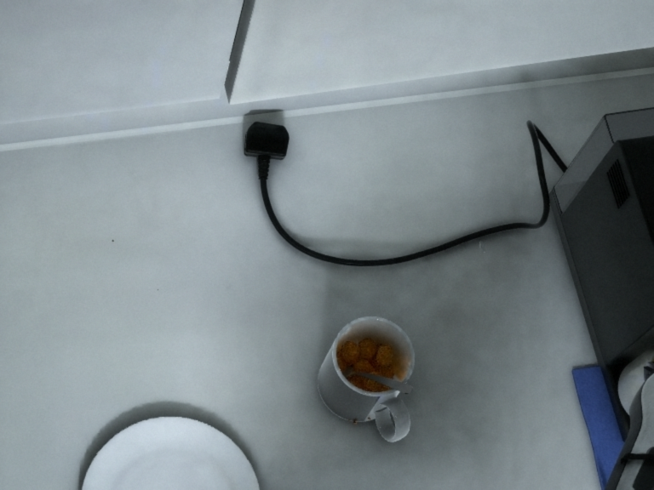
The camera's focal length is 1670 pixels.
Which is nearest the camera out of the spot at x=524, y=210 and the spot at x=539, y=54?
Answer:
The spot at x=539, y=54 is the nearer one.
Work out how far the spoon at x=394, y=384 is from the blue cloth at x=599, y=415. Give it in centimeters.
Answer:
My estimate is 27 centimeters.
What distance is there between the spot at x=339, y=111 and the spot at x=367, y=297 in centimeters?
Answer:
I get 24 centimeters.
From the camera's viewpoint, is the spot at x=538, y=114 closer in than the spoon at x=394, y=384?
Answer:
No
how far away is the spot at x=339, y=111 from the camera in this shot
Give it in centimeters.
Answer:
Maybe 198 centimeters.
Tell me the distance between the camera and the blue cloth at x=599, y=415. Give it in centimeters.
Answer:
Around 188 centimeters.
